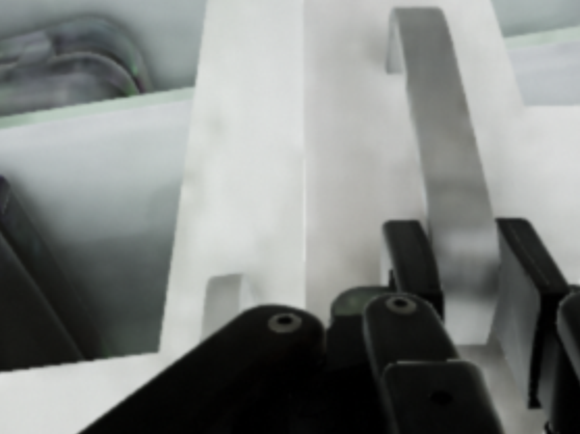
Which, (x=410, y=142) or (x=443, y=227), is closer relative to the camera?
(x=443, y=227)

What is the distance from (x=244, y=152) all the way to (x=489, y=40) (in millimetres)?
161

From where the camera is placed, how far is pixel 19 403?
30.9cm

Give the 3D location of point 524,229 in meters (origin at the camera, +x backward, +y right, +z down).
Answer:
(-0.159, 0.048, 0.003)

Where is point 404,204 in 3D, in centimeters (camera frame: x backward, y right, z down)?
(-19.6, 2.8, -0.3)

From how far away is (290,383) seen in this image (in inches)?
4.64

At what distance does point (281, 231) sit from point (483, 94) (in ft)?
0.448

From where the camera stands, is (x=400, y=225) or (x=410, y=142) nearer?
(x=400, y=225)

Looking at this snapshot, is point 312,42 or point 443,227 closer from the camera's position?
point 443,227

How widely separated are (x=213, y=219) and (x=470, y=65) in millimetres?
155

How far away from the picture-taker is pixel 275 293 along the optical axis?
31.9 cm

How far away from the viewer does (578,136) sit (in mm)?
212

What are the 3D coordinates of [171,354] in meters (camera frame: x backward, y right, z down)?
(-0.310, -0.045, 0.052)

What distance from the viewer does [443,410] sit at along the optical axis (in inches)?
3.66

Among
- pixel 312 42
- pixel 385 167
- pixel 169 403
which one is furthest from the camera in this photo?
pixel 312 42

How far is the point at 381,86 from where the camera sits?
0.749 ft

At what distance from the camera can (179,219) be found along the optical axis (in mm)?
358

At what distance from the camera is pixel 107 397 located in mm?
303

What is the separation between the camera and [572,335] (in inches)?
4.65

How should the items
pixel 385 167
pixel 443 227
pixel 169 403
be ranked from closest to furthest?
pixel 169 403 → pixel 443 227 → pixel 385 167

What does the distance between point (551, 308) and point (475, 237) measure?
0.027 m

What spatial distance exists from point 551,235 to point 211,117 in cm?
24.2
